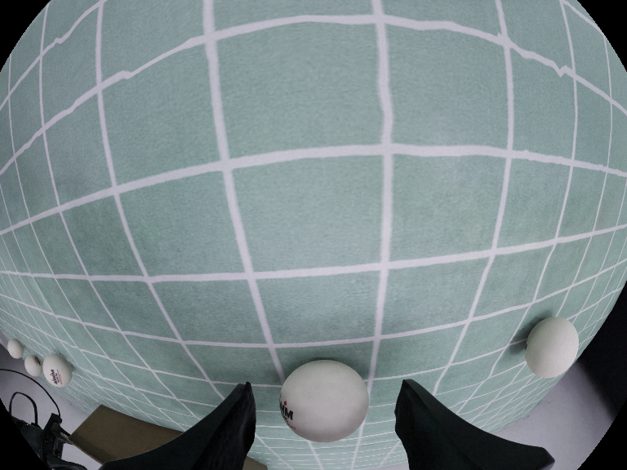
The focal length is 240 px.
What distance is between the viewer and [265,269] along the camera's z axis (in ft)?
0.273

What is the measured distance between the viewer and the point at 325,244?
0.259ft

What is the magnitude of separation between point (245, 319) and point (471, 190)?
0.326 ft

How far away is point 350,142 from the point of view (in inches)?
2.55

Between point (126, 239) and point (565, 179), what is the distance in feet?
0.626

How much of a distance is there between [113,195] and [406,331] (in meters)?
0.135

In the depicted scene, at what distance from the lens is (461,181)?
69mm

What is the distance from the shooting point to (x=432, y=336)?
101 mm

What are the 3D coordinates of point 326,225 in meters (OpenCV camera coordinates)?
(0.004, -0.003, 0.076)

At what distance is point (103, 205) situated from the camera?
71mm

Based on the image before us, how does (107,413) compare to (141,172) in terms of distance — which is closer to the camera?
(141,172)

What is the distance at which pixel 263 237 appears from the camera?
0.078 metres

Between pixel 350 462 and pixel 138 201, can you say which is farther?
pixel 350 462

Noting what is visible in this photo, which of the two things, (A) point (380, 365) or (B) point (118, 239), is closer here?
(B) point (118, 239)

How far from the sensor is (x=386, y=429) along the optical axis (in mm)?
162

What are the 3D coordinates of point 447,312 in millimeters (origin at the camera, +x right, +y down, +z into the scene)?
(61, 35, 95)

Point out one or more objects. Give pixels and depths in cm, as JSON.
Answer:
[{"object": "white table tennis ball", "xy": [316, 405], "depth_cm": 7.6}]

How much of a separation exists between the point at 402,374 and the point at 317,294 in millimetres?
79
